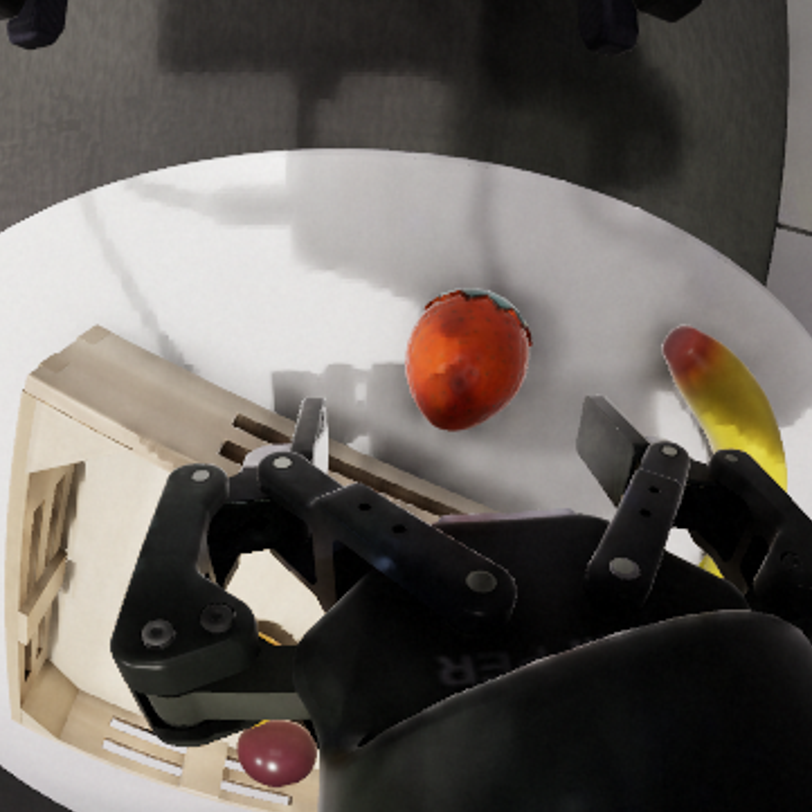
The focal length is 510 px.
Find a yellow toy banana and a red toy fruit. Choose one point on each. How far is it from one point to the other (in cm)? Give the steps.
Yellow toy banana: pixel (707, 392), depth: about 17.3 cm
Red toy fruit: pixel (473, 329), depth: about 15.6 cm
Gap in the image plane: about 10.6 cm
Depth gap = 17.3 - 15.6 = 1.7 cm
Total distance = sqrt(gap in the image plane^2 + depth gap^2) = sqrt(10.6^2 + 1.7^2) = 10.7 cm
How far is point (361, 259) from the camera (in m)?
0.181
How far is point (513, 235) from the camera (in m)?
0.178
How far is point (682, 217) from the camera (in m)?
0.887
